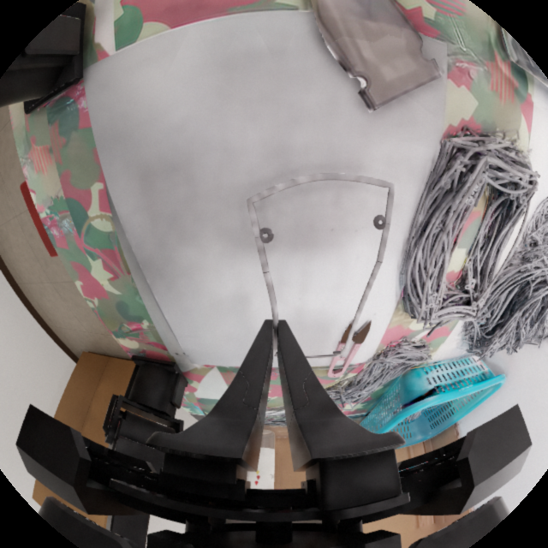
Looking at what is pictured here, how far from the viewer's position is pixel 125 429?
157mm

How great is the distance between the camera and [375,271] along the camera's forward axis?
0.09m

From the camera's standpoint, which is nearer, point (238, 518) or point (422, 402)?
point (238, 518)

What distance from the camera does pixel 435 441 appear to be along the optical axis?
12.90 inches

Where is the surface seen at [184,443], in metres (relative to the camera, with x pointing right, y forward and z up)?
(-0.023, 0.046, -0.044)

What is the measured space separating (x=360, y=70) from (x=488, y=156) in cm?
8.0

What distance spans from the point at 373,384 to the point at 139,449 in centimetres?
28.2

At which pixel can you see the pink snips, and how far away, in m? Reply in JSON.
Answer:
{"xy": [360, 337], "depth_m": 0.204}

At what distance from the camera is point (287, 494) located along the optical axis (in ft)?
0.17

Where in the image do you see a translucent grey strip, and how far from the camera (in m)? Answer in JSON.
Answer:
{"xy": [373, 60], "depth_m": 0.072}

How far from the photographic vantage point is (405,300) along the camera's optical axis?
0.562ft

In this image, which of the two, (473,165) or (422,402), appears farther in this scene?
(422,402)

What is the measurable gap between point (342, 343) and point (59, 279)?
1.93m

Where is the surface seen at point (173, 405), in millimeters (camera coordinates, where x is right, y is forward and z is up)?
(-122, 231, -159)

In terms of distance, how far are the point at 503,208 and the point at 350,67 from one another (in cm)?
14.5

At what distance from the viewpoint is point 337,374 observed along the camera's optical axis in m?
0.25

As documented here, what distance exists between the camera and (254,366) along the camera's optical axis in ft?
0.28

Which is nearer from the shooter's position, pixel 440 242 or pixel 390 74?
pixel 390 74

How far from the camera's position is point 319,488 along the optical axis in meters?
0.04

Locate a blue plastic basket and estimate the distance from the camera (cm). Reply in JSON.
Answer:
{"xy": [419, 396], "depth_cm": 21.4}
